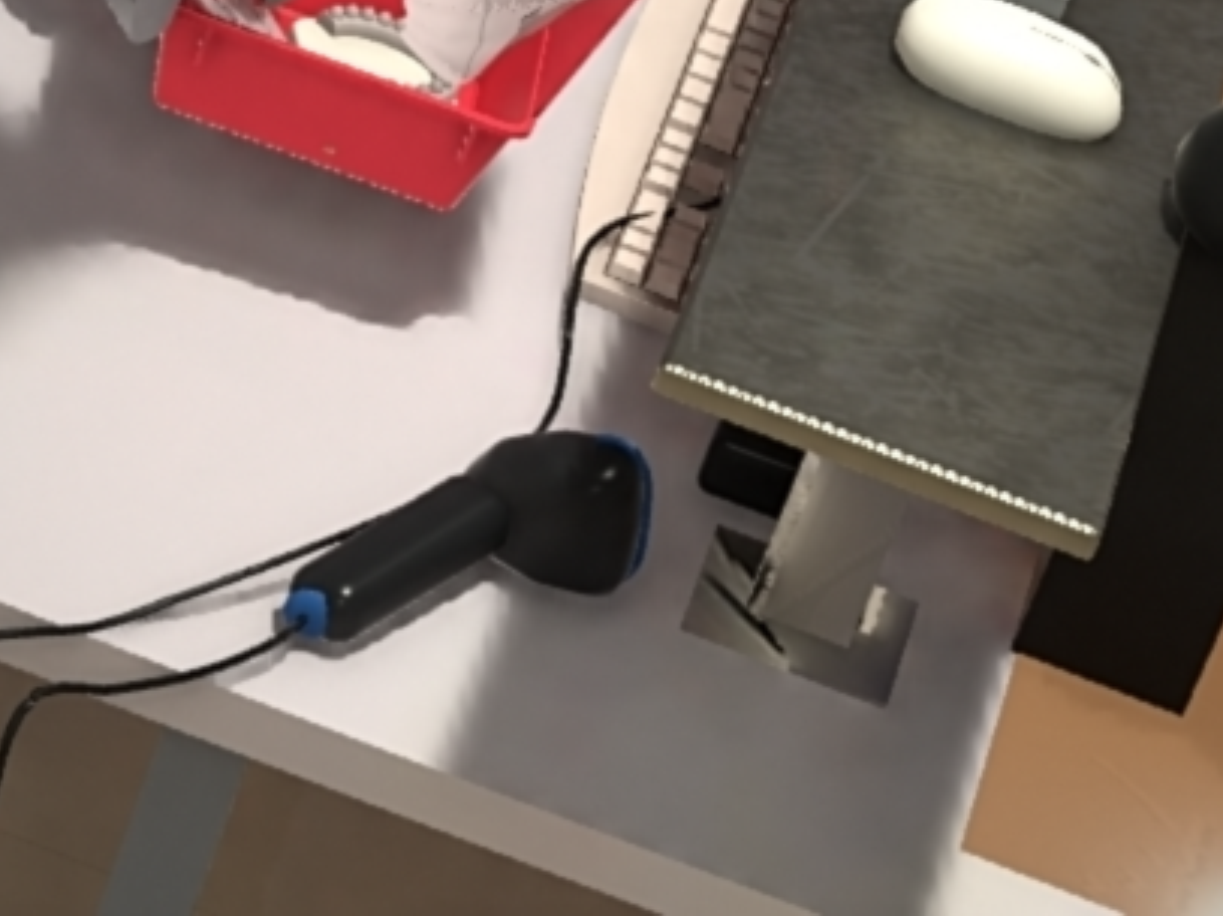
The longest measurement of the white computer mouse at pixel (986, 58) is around 0.11 m.
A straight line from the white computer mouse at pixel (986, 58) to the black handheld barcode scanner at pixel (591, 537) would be 0.28 m long.
